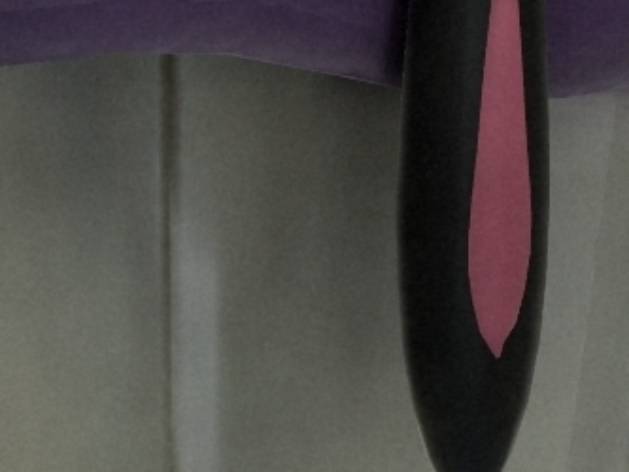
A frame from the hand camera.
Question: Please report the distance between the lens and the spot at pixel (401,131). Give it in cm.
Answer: Estimated at 10.3cm.

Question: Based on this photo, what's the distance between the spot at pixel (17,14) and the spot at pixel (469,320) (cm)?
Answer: About 4.4cm apart.

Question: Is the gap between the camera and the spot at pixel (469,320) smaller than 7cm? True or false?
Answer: False.

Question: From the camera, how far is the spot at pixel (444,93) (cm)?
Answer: The depth is 9.8cm.

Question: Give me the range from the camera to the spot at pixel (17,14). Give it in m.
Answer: Estimated at 0.087m.

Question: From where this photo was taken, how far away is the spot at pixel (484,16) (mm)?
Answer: Its depth is about 95mm.

